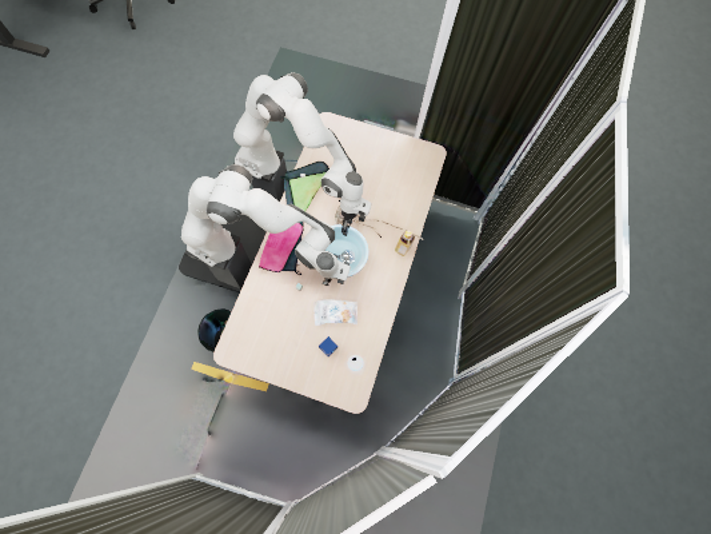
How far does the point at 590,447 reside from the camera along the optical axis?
2.661 m

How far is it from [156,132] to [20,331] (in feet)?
4.994

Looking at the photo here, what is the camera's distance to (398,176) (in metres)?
2.403

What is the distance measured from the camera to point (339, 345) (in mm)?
2101

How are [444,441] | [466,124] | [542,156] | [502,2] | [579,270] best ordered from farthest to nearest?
[466,124] → [542,156] → [502,2] → [579,270] → [444,441]

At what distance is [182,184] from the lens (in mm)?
3130

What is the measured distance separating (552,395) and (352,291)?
4.626 ft

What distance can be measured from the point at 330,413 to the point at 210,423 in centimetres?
66.7

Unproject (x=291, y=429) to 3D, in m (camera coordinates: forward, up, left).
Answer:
(2.634, -0.897, 0.356)

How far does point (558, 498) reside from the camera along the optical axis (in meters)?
2.567

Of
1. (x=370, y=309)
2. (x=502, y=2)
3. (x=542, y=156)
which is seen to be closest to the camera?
(x=502, y=2)

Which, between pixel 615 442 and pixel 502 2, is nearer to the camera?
pixel 502 2

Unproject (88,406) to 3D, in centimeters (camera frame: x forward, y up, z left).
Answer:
(263.3, -78.0, 149.4)

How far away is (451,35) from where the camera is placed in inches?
74.87

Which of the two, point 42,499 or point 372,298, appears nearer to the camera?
point 372,298

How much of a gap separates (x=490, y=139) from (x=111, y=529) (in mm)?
2173

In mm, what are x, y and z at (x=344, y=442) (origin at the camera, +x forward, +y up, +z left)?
(2621, -963, 60)

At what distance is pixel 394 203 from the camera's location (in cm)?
235.0

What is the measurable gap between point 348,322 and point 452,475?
1.134 m

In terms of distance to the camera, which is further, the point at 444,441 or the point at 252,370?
the point at 252,370

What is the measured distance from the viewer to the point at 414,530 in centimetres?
248.7

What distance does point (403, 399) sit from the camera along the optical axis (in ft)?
8.894

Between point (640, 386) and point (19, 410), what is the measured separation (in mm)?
3516
